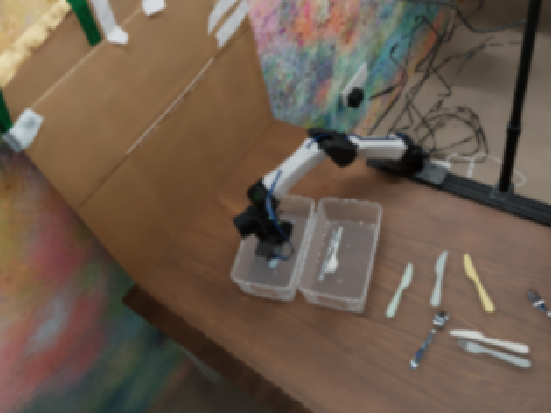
I wonder if pixel (303, 32) is further away from the camera than the clear plastic container at (329, 216). (yes/no) yes
what depth is pixel (466, 342) at
Use metres. Leave out the unit. 1.42
From this vantage point, how far off is pixel (160, 107) (metres)? Leave out the unit. 1.47
Guess how far pixel (48, 291) is from the lens. Use metres. Leave out the unit. 1.41
The clear plastic container at (329, 216) to pixel (439, 83), how far (metres)? Leave out the unit. 1.65
How much farther from the viewer is pixel (383, 303) than pixel (83, 121) (metres)? Leave out the unit. 0.25
is the camera less than 4 m away from pixel (439, 83)
(yes/no) yes
Quick check: how far is pixel (383, 303) from pixel (303, 32) (metres)? Leave out the unit. 1.05
